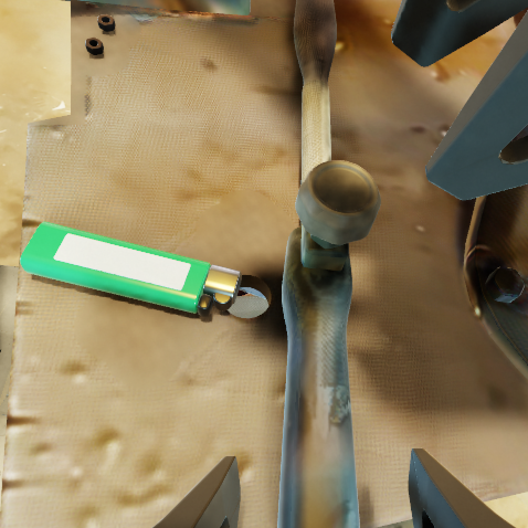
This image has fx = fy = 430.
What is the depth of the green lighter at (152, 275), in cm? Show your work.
Real size ≈ 8.2 cm
Endpoints: (27, 244), (236, 297)
Size in the image = √((236 − 27)² + (297 − 244)²) = 216 px
Depth = focal length × real size ÷ size in the image = 430 × 8.2 ÷ 216 = 16.3 cm
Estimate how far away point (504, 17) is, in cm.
11.3
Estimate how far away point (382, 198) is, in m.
0.222
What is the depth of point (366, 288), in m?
0.197
